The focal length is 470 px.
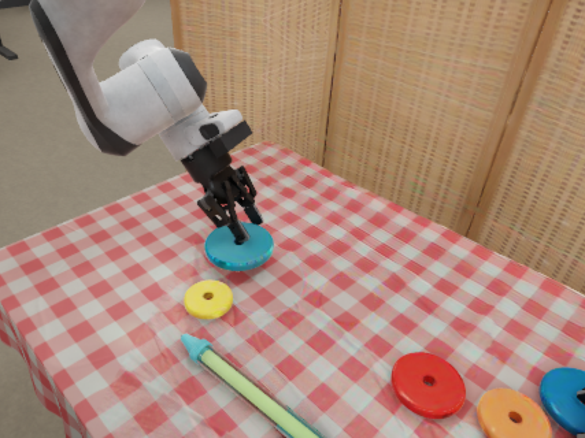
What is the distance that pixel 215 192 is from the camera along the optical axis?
75.4cm

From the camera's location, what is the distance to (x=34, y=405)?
133.7cm

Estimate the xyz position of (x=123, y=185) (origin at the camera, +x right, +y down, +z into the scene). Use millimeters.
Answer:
(-834, -166, 2286)

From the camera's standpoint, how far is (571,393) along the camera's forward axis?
63.3 cm

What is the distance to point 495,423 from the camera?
591 mm

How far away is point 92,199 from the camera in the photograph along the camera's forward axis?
2179 mm

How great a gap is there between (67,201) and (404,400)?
1974 mm

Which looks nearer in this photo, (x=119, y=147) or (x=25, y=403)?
(x=119, y=147)

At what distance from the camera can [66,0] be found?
0.425 m

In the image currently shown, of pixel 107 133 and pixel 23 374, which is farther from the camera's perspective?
pixel 23 374

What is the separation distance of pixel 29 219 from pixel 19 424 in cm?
101.7

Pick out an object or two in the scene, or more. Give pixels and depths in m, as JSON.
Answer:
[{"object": "yellow ring disc", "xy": [199, 290], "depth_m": 0.747}, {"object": "red ring disc", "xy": [418, 400], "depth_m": 0.611}, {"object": "teal ring disc", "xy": [226, 244], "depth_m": 0.788}, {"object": "toy pump", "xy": [285, 419], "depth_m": 0.563}]

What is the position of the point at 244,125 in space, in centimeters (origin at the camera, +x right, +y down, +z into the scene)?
(-7.9, -15.3, 76.1)

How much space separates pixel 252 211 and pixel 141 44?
32.2 centimetres

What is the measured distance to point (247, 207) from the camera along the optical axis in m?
0.830

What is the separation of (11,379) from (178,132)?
3.759 feet

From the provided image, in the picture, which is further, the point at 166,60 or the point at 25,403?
the point at 25,403

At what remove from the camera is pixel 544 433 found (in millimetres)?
584
